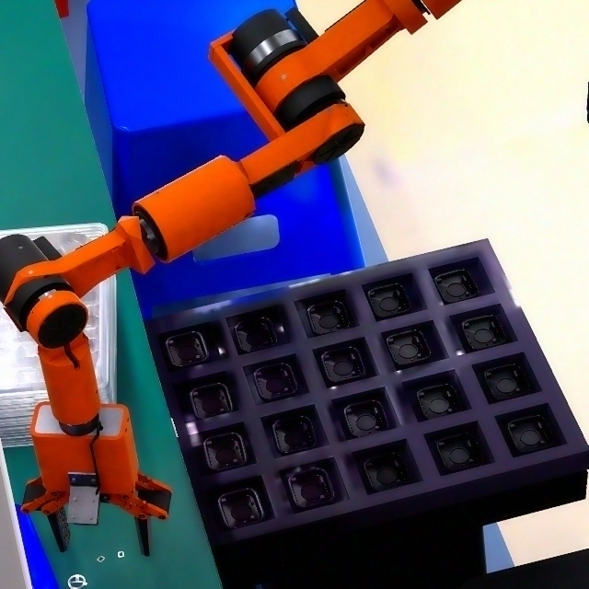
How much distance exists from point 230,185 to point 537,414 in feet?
2.340

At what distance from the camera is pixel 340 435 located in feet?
7.578

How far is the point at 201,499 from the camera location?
2259mm

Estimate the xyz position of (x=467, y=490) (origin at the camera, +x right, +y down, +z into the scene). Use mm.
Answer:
(192, 218, 2268)

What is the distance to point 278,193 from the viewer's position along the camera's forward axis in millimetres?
2881

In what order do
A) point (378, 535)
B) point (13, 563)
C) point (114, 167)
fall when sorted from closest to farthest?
point (13, 563) < point (378, 535) < point (114, 167)

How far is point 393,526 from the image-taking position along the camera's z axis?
2273 mm

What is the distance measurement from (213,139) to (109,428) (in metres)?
1.065

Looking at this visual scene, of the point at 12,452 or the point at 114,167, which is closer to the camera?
the point at 12,452

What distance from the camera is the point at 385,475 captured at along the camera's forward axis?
2286mm

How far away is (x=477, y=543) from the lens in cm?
239.5

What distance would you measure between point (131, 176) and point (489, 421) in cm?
73.7

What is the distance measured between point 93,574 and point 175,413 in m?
0.428

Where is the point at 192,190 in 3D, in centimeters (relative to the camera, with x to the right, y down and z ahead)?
(-8.7, -8.9, 174.4)

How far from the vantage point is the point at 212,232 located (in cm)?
175.5

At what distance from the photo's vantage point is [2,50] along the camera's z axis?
2466mm

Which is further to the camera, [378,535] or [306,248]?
[306,248]
